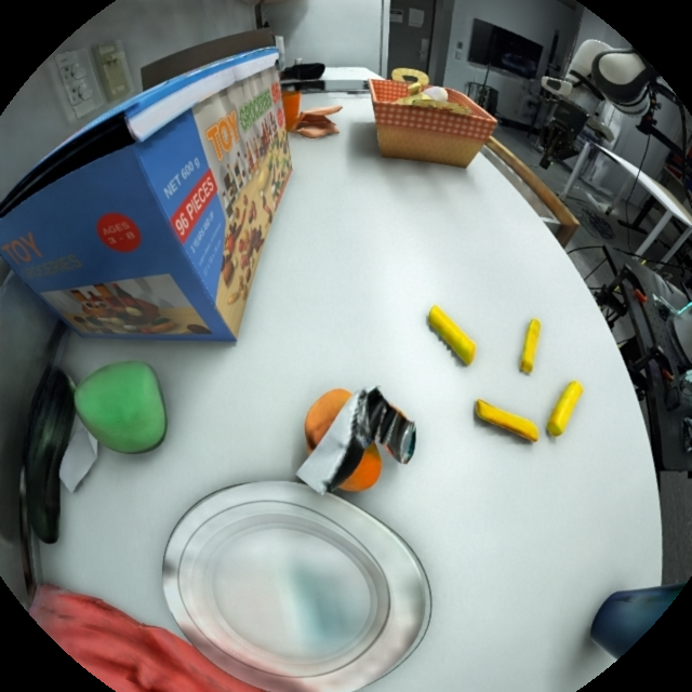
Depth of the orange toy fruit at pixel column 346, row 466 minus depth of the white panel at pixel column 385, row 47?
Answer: -94.2 cm
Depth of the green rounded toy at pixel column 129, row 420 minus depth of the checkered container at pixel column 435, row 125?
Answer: -16.6 cm
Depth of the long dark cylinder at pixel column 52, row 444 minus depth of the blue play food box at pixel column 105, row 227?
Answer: 3.9 cm
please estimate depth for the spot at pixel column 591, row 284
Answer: 146.5 cm
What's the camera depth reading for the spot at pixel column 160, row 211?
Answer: 10.6 cm
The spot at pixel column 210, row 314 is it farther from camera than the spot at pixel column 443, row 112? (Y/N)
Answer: N
